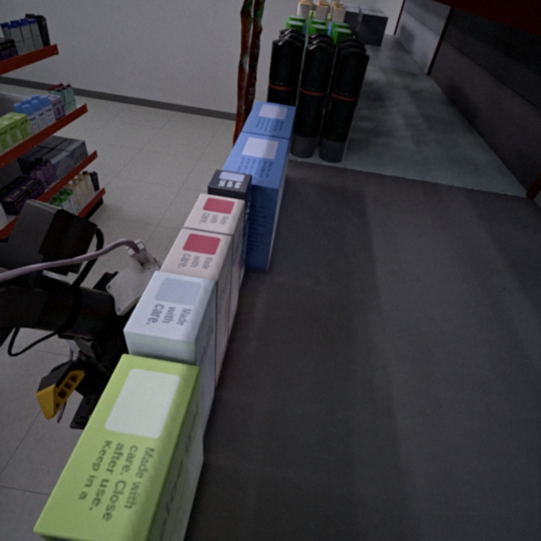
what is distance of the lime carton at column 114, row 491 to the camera Approx. 13.5 centimeters.
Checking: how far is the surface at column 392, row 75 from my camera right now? Approx. 122.1 centimeters.
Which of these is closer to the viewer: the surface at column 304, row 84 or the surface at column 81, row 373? The surface at column 81, row 373.
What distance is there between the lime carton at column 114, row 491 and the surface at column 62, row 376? Approx. 40.6 centimeters.
